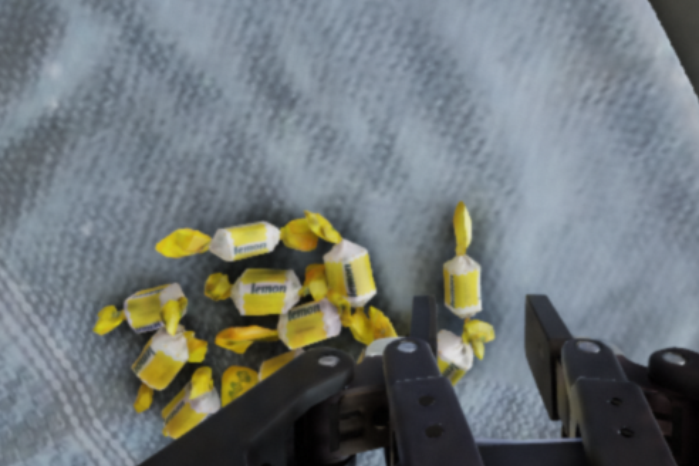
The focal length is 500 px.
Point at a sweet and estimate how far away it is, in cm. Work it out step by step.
Location: (458, 291)
Edge pixels: (462, 201), (462, 317)
Apparent size = 317 - 201 = 116 px
Real size ≈ 4.4 cm
Distance = focal length × real size / apparent size = 500 × 4.4 / 116 = 19.0 cm
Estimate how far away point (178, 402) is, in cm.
19.6
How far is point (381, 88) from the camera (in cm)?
19.1
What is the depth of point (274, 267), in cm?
19.9
